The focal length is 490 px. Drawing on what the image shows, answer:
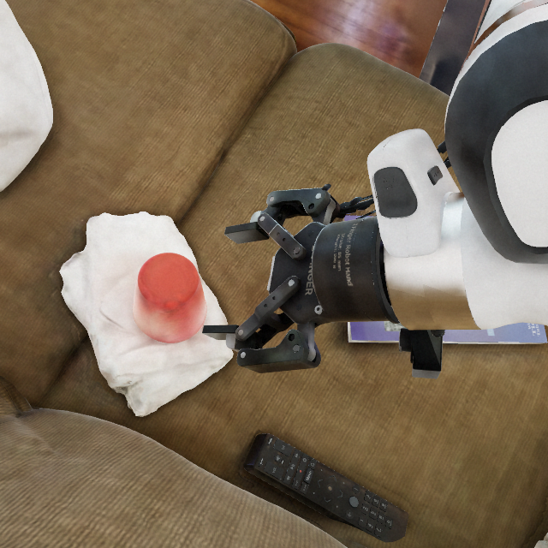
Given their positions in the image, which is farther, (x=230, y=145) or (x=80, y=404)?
(x=230, y=145)

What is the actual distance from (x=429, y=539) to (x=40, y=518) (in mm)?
382

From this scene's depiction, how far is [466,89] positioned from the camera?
21.6 centimetres

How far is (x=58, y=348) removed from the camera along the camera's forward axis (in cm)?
53.4

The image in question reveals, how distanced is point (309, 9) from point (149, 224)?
3.511ft

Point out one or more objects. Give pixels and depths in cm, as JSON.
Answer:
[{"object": "red cup", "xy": [163, 312], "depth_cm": 45.5}]

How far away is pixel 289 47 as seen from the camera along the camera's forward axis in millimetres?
699

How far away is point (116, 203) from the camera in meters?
0.571

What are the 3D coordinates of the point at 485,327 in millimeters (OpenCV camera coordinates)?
(128, 32, 296)

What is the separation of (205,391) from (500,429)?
1.073 feet

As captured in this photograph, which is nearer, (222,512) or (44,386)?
(222,512)

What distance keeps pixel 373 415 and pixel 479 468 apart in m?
0.124

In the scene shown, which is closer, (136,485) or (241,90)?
(136,485)

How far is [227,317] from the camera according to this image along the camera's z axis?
0.554 m

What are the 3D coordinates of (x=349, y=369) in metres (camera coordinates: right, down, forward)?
(0.085, 0.107, 0.550)

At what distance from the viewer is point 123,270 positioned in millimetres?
532

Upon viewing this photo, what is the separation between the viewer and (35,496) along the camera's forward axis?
1.052ft

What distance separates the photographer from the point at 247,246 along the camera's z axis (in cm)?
58.2
